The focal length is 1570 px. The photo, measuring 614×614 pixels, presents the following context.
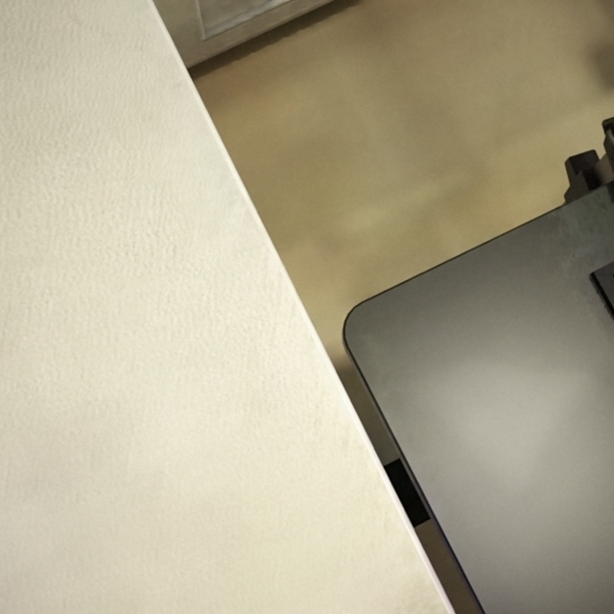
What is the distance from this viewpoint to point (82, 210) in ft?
2.543

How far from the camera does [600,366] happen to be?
952 mm

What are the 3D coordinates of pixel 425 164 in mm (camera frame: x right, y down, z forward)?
(132, -159, 1748)

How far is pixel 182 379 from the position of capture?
2.496 feet

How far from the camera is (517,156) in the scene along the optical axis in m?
1.749

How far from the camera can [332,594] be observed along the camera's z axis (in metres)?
0.743

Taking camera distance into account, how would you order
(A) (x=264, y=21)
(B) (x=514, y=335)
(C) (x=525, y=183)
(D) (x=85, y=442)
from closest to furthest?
(D) (x=85, y=442) → (B) (x=514, y=335) → (A) (x=264, y=21) → (C) (x=525, y=183)

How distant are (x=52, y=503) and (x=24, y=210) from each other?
0.145m

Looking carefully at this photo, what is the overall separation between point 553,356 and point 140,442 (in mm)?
305

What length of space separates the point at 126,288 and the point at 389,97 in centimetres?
103.4

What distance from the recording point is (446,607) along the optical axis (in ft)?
2.434

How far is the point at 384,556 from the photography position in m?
0.746

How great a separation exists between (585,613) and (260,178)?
0.907 meters

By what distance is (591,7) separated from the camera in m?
1.779

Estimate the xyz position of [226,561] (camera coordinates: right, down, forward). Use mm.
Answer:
(-38, 121, 746)

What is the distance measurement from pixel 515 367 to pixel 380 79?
86.6 cm

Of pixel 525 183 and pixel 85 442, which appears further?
pixel 525 183

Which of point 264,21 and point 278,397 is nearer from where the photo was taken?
point 278,397

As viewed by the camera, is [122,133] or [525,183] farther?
[525,183]

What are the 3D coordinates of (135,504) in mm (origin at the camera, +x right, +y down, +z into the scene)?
(-82, 94, 751)

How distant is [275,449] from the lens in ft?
2.476

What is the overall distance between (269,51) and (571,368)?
35.62 inches

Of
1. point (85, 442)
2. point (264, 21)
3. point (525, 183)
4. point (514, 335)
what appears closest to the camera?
point (85, 442)
